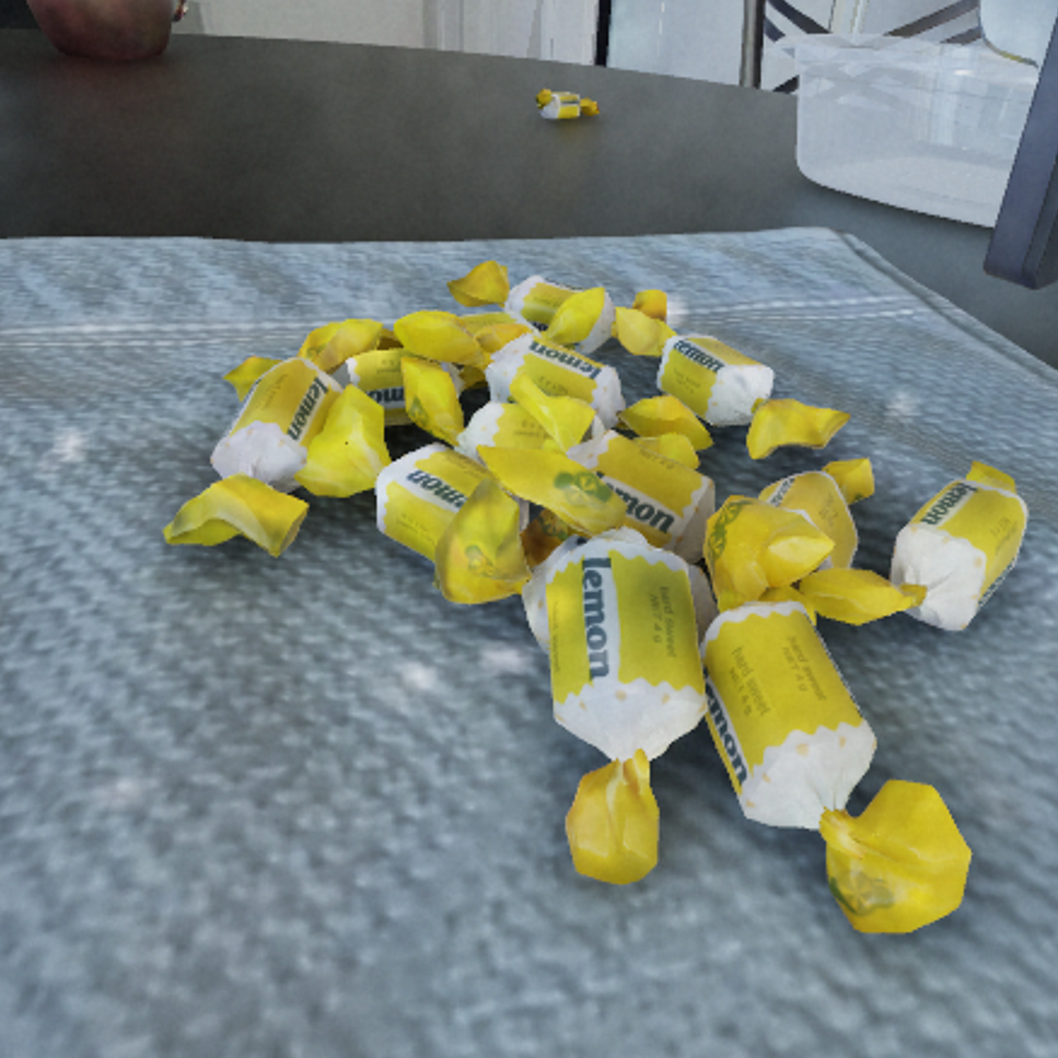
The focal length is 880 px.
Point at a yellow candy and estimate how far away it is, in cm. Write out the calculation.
Location: (979, 510)
Edges: (901, 529), (966, 625)
Apparent size = √((966 - 901)² + (625 - 529)²) = 116 px
Actual size ≈ 1.6 cm
Depth = focal length · actual size / apparent size = 880 · 1.6 / 116 = 12.1 cm
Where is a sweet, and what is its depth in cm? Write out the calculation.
Location: (638, 626)
Edges: (570, 459), (657, 828)
Apparent size = √((657 - 570)² + (828 - 459)²) = 379 px
Actual size ≈ 4.1 cm
Depth = focal length · actual size / apparent size = 880 · 4.1 / 379 = 9.5 cm
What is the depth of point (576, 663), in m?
0.092
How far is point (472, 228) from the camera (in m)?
0.303
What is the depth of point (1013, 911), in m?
0.091
